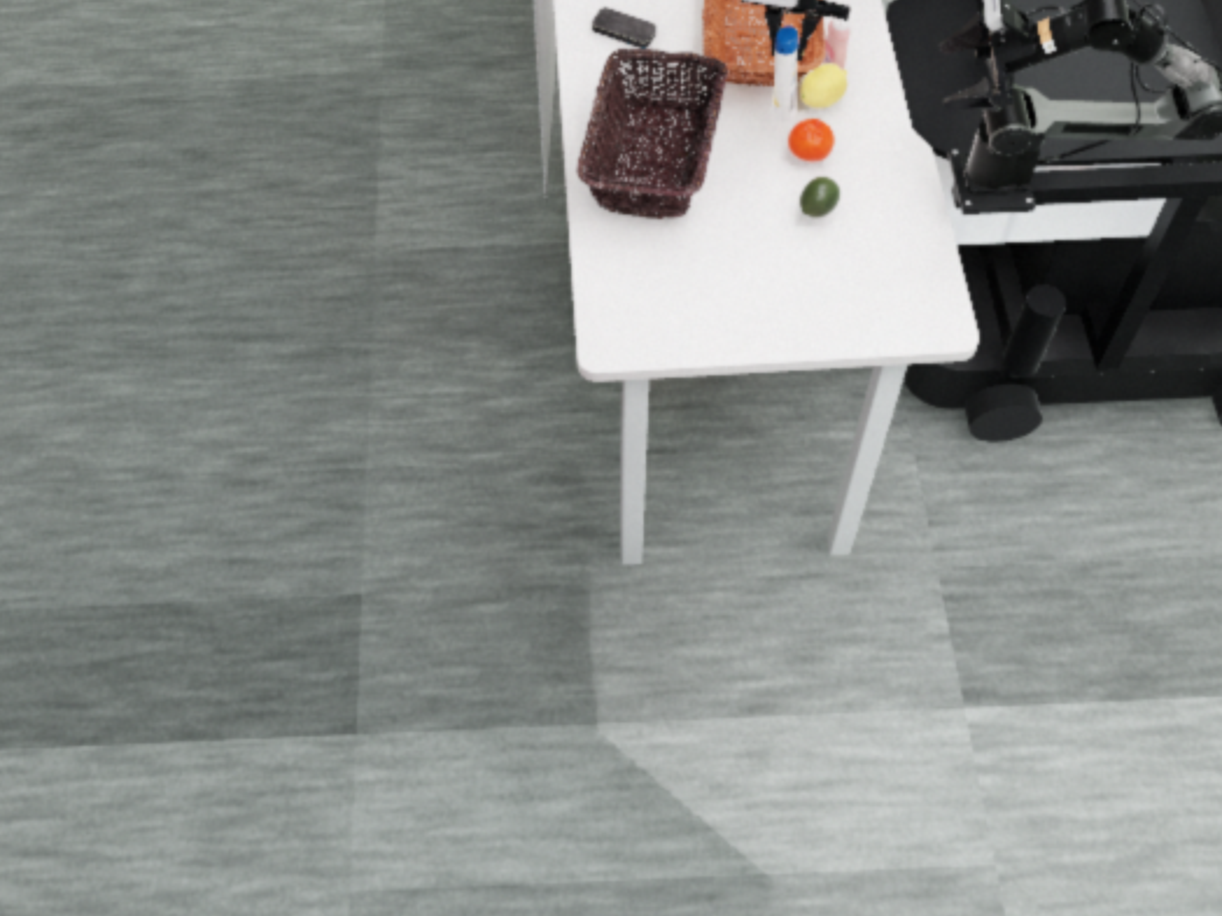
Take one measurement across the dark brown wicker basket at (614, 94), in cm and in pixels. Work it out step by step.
True size ≈ 19.9 cm
Edges: (590, 118), (710, 145)
Size in pixels = sqrt((710 - 590)^2 + (145 - 118)^2) = 123 px
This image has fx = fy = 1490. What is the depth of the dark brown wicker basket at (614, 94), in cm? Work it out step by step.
Distance = focal length * true size / size in pixels = 1490 * 19.9 / 123 = 241.1 cm
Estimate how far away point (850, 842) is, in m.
2.556
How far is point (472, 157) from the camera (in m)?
3.455
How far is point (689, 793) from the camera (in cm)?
261.4
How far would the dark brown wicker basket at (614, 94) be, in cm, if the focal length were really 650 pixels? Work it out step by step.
Distance = focal length * true size / size in pixels = 650 * 19.9 / 123 = 105.2 cm
